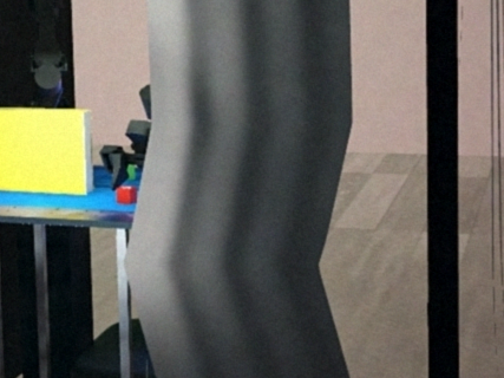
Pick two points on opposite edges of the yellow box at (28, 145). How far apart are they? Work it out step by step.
True size ≈ 17.0 cm
Opposite edges: (27, 191), (29, 108)
Size in pixels = sqrt((29 - 27)^2 + (191 - 108)^2) = 83 px
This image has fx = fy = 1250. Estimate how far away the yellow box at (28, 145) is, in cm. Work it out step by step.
Depth = focal length * true size / size in pixels = 1250 * 17.0 / 83 = 256.0 cm
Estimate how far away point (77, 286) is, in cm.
309.5
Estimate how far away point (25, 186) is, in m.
2.559
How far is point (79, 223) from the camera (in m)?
2.307
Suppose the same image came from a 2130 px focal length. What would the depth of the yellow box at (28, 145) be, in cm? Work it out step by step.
Depth = focal length * true size / size in pixels = 2130 * 17.0 / 83 = 436.3 cm
